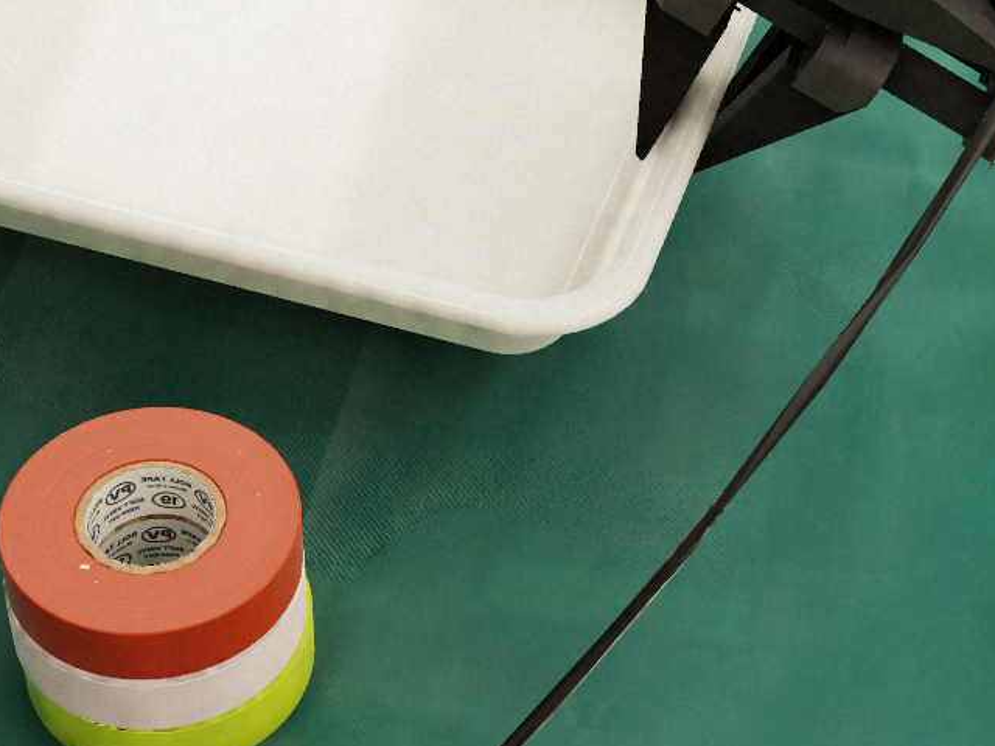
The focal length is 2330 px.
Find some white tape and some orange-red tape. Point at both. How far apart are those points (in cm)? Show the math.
White tape: at (126, 712), depth ≈ 58.7 cm
Orange-red tape: at (157, 634), depth ≈ 56.7 cm
Difference in the image plane ≈ 2.6 cm
Depth difference = 58.7 − 56.7 = 2.0 cm
Distance = √(difference in the image plane² + depth difference²) = √(2.6² + 2.0²) = 3.3 cm
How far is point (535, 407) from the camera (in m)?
0.711
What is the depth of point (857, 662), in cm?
65.7
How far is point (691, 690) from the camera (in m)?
0.644
